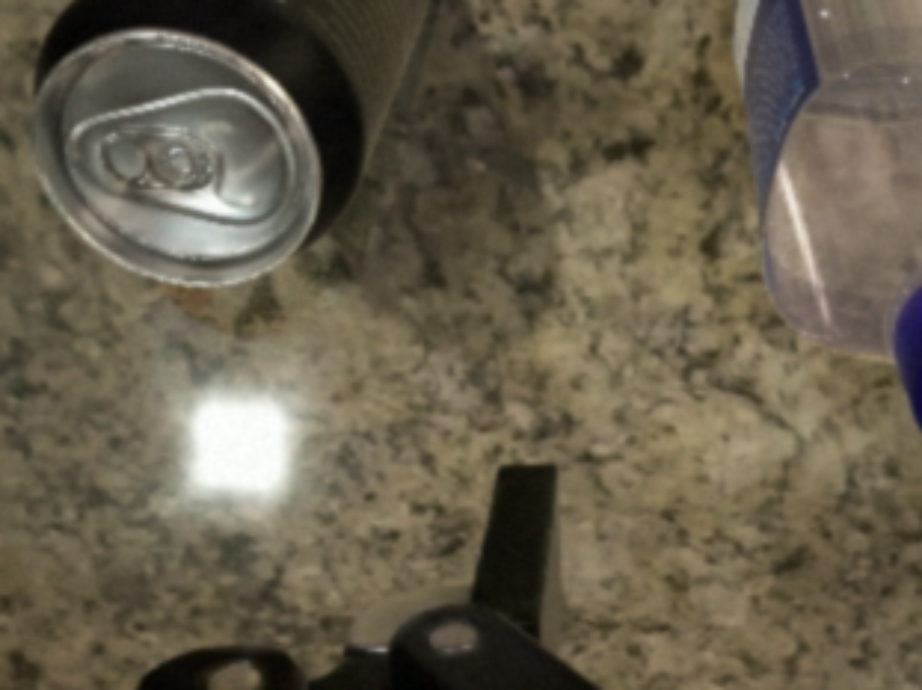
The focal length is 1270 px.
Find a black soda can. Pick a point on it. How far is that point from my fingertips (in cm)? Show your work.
Where the fingertips would meet: pixel (876, 488), depth ~ 17.2 cm
Black soda can: pixel (244, 42), depth ~ 23.4 cm
Ahead = object depth - fingertip depth = 23.4 - 17.2 = 6.2 cm
Right of the fingertips ~ -10.4 cm
Down from the fingertips ~ -7.4 cm
Distance = sqrt(ahead**2 + right**2 + down**2) = sqrt(6.2**2 + (-10.4)**2 + (-7.4)**2) = 14.2 cm
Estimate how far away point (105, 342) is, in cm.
41.9
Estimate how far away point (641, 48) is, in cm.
35.7
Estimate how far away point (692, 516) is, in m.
0.459
